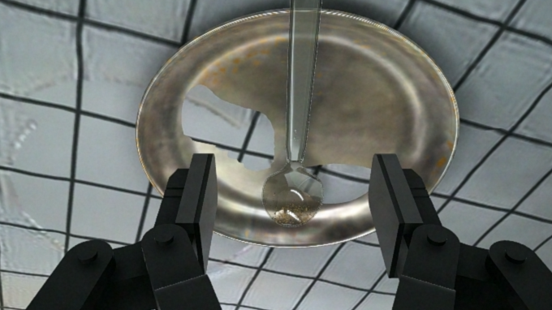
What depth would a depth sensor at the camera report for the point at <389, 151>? Roughly 23.2 centimetres
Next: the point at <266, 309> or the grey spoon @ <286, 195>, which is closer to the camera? The grey spoon @ <286, 195>
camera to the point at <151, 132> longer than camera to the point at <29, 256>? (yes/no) No
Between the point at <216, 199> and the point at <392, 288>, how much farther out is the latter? Roughly 14.8 centimetres
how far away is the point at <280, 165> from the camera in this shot Roughly 23.8 centimetres
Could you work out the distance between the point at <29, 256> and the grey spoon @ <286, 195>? Roughly 16.1 centimetres
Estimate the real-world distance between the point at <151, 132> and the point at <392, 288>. Roughly 19.4 centimetres
